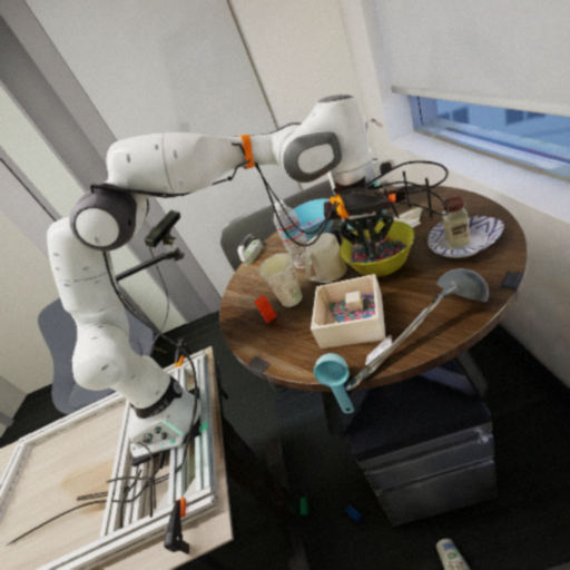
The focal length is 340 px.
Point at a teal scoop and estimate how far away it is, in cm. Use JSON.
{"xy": [328, 373], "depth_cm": 63.2}
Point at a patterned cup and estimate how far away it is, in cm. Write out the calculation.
Location: (276, 271)
Opposite edges: (272, 255), (286, 307)
Apparent size = sqrt((286 - 272)^2 + (307 - 255)^2) = 54 px
Actual size: about 13.4 cm
Distance = focal length * actual size / apparent size = 340 * 13.4 / 54 = 84.4 cm
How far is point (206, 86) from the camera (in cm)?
201.3
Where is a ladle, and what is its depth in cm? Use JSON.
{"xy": [454, 285], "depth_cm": 59.9}
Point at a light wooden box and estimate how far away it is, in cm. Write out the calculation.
Location: (357, 332)
Opposite edges: (313, 316), (382, 306)
Apparent size = sqrt((382 - 313)^2 + (316 - 306)^2) = 70 px
Actual size: about 14.1 cm
Distance = focal length * actual size / apparent size = 340 * 14.1 / 70 = 68.5 cm
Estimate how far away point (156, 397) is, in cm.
86.3
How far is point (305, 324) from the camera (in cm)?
77.2
